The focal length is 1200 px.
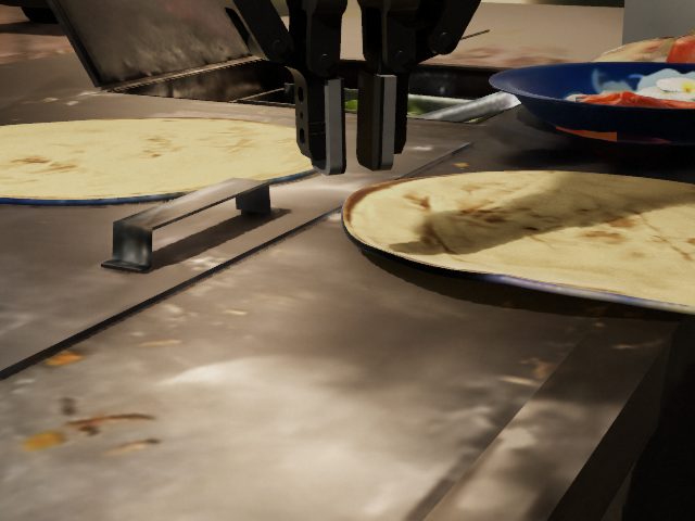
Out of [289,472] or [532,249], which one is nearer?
[289,472]

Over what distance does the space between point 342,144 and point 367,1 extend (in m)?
0.06

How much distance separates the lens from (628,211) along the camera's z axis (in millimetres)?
584

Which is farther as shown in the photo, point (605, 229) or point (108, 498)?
point (605, 229)

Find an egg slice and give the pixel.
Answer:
(679, 87)

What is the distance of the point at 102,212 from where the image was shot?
595mm

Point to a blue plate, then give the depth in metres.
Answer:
(564, 78), 0.917 metres

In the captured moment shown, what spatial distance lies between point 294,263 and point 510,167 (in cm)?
23.3

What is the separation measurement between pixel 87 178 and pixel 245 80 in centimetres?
55.8

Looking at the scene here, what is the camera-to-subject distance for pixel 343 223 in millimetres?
552

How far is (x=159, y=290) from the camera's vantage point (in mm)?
474

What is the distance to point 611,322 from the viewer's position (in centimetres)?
44.5

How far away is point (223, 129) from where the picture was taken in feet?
2.60

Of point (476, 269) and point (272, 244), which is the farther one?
point (272, 244)

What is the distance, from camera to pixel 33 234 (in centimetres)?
55.4

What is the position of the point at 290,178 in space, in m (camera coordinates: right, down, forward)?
(-0.031, -0.045, 0.657)

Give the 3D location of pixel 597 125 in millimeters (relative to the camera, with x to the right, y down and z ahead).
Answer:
(161, -87, 770)

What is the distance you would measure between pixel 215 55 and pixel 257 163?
504 millimetres

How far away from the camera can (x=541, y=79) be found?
2.962ft
